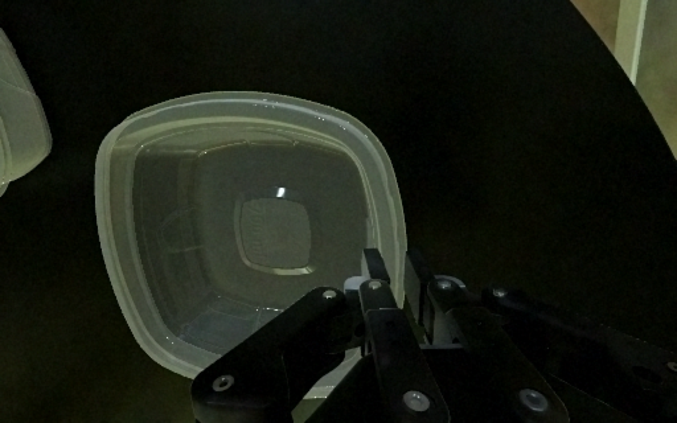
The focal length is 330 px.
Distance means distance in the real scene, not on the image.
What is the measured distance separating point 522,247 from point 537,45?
0.377ft

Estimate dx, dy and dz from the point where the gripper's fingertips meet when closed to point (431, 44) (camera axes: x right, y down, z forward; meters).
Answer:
(0.026, -0.122, 0.012)

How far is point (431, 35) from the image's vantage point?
182mm

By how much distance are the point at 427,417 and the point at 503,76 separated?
0.585ft

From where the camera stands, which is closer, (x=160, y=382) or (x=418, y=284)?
(x=418, y=284)

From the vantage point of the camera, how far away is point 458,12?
0.177 m

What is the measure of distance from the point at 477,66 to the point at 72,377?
17.75 inches

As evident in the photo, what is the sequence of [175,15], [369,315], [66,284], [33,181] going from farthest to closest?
[66,284] > [33,181] > [175,15] > [369,315]

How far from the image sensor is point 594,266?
0.198 meters

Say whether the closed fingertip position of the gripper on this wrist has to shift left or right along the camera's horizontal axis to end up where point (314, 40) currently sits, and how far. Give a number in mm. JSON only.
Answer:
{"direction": "left", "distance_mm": 41}

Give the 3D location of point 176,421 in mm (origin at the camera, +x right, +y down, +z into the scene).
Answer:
(-156, 202, 316)

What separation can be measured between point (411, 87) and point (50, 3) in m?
0.251

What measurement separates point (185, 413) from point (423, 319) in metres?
0.290

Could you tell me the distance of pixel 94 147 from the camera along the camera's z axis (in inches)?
9.78

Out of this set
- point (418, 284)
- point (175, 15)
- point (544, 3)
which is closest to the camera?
point (418, 284)

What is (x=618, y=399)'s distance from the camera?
8.4 centimetres

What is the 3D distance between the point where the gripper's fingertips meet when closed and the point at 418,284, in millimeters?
35

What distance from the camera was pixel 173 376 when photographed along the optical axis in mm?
300

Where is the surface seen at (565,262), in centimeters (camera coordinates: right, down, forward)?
(13.9, 3.1, 20.1)

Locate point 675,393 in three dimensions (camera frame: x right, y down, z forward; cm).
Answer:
(7.9, 4.3, 7.7)

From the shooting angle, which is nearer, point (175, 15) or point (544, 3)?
point (544, 3)

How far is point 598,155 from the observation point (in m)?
0.182

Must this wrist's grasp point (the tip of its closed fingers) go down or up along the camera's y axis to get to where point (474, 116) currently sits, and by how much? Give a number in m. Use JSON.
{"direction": "up", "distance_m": 0.083}

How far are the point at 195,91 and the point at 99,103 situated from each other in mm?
79

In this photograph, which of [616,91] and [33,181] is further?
[33,181]

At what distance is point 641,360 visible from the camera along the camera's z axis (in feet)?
0.286

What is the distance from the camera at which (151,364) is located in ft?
0.989
